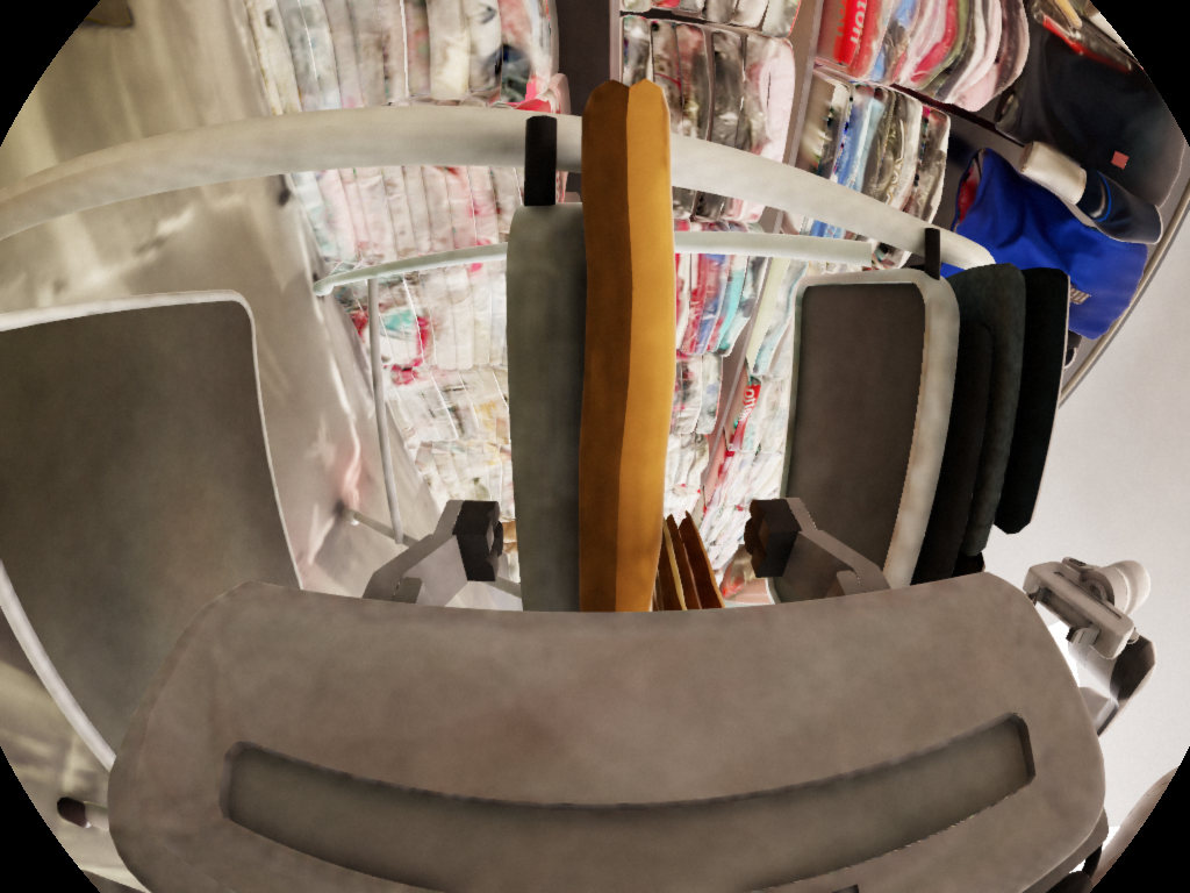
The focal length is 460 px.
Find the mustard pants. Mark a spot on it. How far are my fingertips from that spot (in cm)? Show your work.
Where the fingertips would meet: pixel (626, 516), depth ~ 13.4 cm
Mustard pants: pixel (619, 558), depth ~ 12.3 cm
Ahead = object depth - fingertip depth = 12.3 - 13.4 = -1.1 cm
Right of the fingertips ~ -0.2 cm
Down from the fingertips ~ 1.0 cm
Distance = sqrt(ahead**2 + right**2 + down**2) = sqrt((-1.1)**2 + (-0.2)**2 + 1.0**2) = 1.5 cm
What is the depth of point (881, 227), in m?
0.216
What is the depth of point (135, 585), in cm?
17.0
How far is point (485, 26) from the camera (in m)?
0.391
